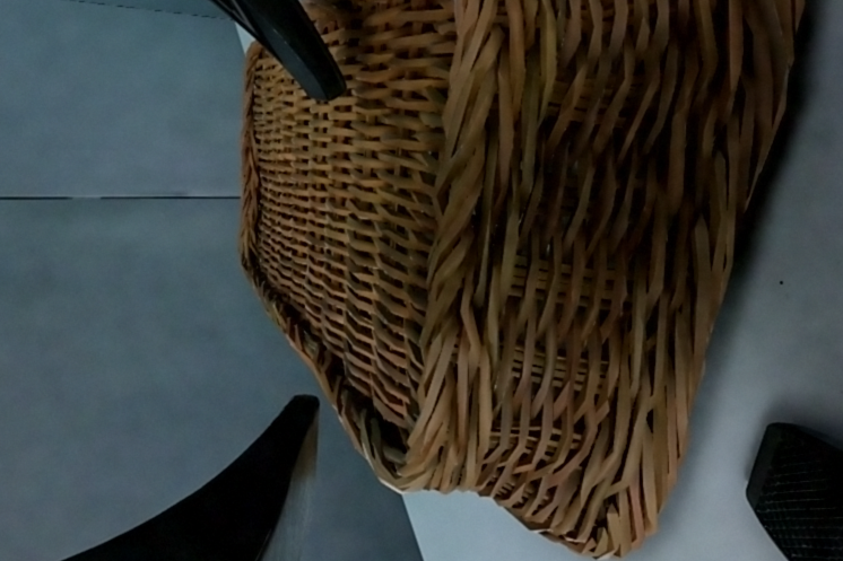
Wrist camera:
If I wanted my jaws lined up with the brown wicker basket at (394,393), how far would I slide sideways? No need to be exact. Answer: 3 cm to the left to line up with the brown wicker basket.
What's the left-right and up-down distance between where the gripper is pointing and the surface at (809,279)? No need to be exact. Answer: Roughly 5 cm to the right and 4 cm up.
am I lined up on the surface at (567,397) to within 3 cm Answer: yes
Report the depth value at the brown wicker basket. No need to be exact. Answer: About 16 cm.
